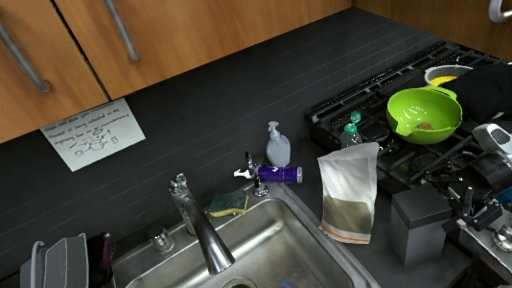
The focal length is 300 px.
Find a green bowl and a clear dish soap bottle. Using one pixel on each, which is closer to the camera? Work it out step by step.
Green bowl: pixel (445, 118), depth ≈ 84.7 cm
Clear dish soap bottle: pixel (346, 136), depth ≈ 74.8 cm
Depths: 74.8 < 84.7
Closer: clear dish soap bottle
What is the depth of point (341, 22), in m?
0.970
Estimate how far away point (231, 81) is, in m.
0.844
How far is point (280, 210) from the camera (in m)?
0.909
